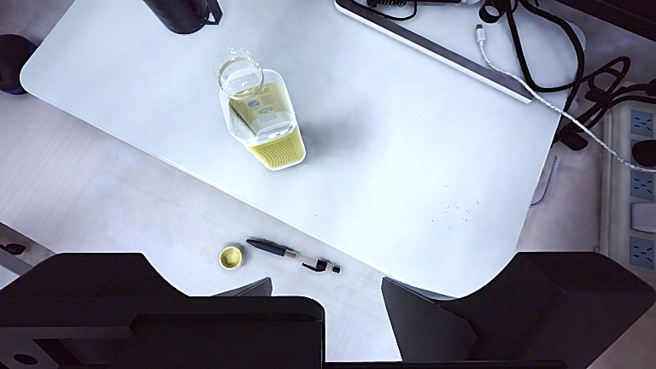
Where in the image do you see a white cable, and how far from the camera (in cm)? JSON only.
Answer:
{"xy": [479, 39], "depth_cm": 32.8}

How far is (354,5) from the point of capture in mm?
331

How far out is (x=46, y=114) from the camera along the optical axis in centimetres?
36.6

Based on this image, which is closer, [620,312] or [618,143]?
[620,312]

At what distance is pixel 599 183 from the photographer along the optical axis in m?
0.358

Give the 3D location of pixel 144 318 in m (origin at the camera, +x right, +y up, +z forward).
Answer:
(-0.029, -0.021, 0.037)

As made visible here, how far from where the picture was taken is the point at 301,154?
271 mm

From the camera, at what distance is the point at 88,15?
0.335 meters

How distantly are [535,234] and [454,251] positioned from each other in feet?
0.534

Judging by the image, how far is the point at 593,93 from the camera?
13.26 inches

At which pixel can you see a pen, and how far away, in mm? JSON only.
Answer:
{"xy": [279, 250], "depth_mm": 326}

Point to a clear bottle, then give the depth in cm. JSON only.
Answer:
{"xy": [265, 92], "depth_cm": 16.3}

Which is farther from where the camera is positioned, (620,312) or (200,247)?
(200,247)

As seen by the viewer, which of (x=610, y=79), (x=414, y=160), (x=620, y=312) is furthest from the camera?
(x=610, y=79)

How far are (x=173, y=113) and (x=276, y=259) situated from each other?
9.77 inches

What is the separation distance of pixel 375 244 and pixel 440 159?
0.471ft

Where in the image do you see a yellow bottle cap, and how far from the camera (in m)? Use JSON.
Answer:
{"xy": [229, 260], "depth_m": 0.332}

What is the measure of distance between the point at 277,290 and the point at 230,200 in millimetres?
150

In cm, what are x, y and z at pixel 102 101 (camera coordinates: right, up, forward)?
(-30.9, 11.4, 31.4)

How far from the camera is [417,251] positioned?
28.7 centimetres

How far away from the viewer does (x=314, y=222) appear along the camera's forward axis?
0.291m
